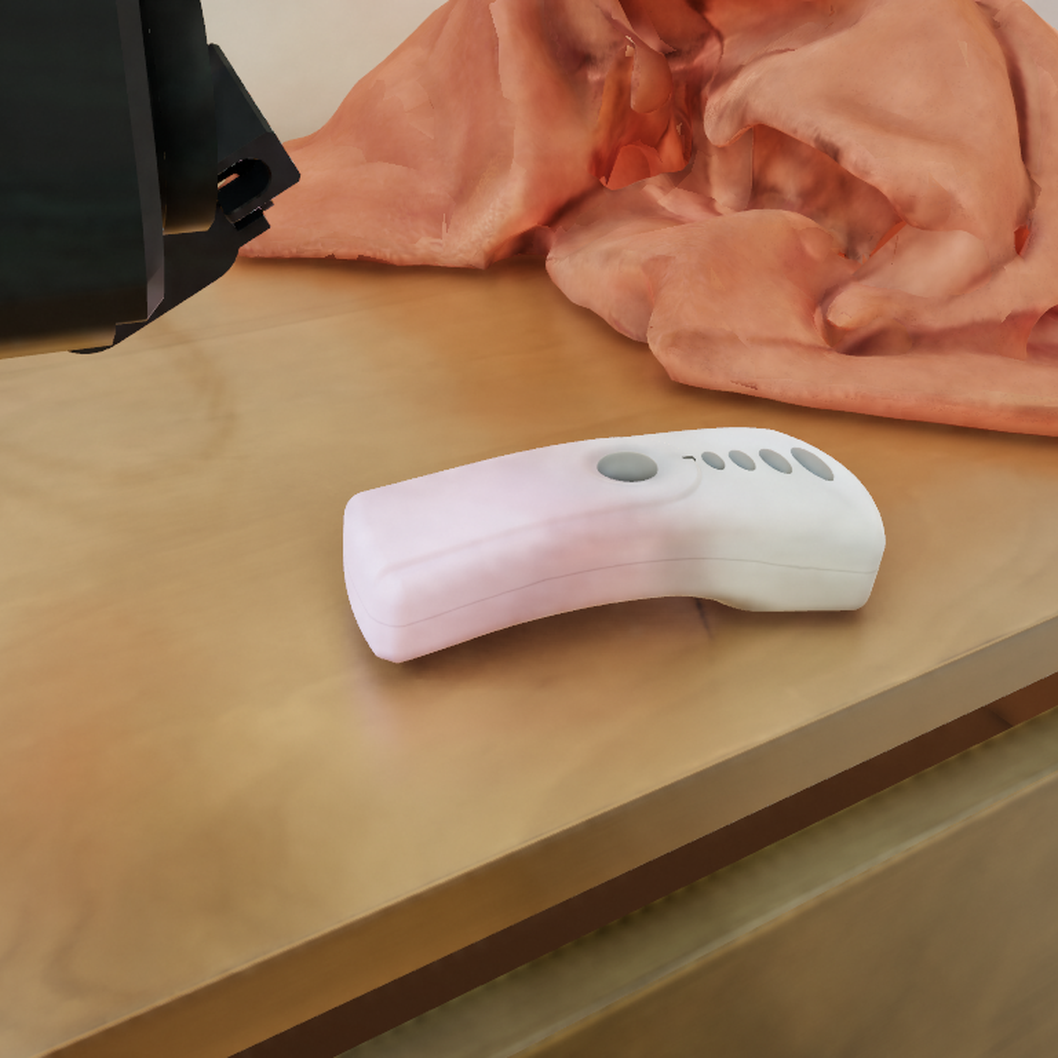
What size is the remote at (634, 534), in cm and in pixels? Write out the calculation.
Physical size ≈ 13.1 cm
Edges: (344, 568), (877, 506)
Size in the image = sqrt((877 - 344)^2 + (568 - 506)^2) = 537 px
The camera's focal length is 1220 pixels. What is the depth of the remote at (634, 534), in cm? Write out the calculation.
Distance = focal length * physical size / size in the image = 1220 * 13.1 / 537 = 29.8 cm
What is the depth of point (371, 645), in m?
0.277
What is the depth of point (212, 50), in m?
0.253
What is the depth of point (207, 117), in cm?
11.5
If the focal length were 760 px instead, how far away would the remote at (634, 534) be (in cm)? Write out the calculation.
Distance = focal length * physical size / size in the image = 760 * 13.1 / 537 = 18.5 cm
